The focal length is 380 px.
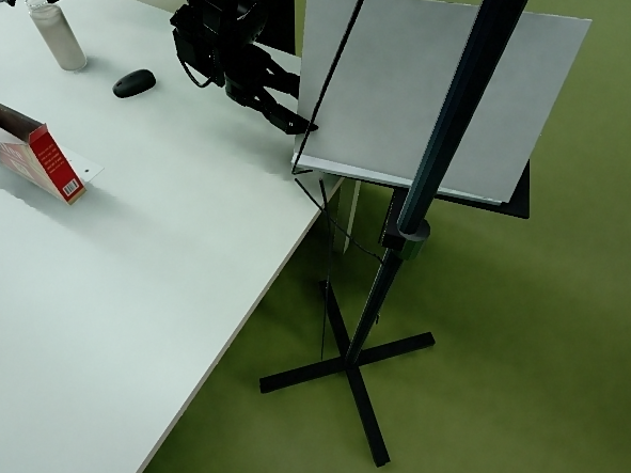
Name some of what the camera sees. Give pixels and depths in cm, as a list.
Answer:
- red coffee carton (25, 152): 65.5 cm
- black computer mouse (128, 87): 91.2 cm
- whitish cylindrical container (65, 49): 92.6 cm

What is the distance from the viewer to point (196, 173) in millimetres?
800

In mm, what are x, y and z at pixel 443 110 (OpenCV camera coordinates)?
(138, -136, 410)

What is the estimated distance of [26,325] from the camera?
2.019ft

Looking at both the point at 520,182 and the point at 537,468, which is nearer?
the point at 520,182

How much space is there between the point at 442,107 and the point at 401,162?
0.212 meters

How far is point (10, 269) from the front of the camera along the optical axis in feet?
2.190

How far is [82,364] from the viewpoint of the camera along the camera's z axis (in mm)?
586

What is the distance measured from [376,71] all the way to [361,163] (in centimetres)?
14.9

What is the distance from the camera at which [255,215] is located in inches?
29.39

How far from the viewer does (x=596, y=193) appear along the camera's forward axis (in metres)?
1.781

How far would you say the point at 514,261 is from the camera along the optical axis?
5.173 feet

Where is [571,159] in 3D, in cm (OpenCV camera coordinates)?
(125.8, -37.9, 189.4)

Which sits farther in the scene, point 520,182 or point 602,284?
point 602,284

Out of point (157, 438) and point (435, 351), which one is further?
point (435, 351)

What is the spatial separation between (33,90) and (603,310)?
199.0 cm

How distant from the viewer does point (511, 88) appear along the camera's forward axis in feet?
1.703

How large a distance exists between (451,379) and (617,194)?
123.9 centimetres
